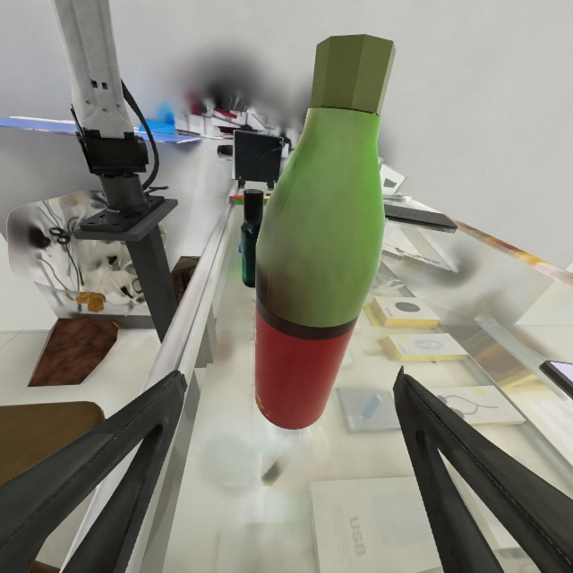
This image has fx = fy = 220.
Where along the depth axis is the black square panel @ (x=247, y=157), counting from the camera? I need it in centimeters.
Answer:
64.8 cm.
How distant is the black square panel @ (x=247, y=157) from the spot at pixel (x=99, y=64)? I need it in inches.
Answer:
Roughly 16.4 in.
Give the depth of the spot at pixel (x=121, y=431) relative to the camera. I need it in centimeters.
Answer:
Roughly 6.4 cm from the viewpoint.
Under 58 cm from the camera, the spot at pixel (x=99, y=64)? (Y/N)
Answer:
Y
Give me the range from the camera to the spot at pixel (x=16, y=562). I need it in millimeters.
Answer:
Approximately 40 mm.
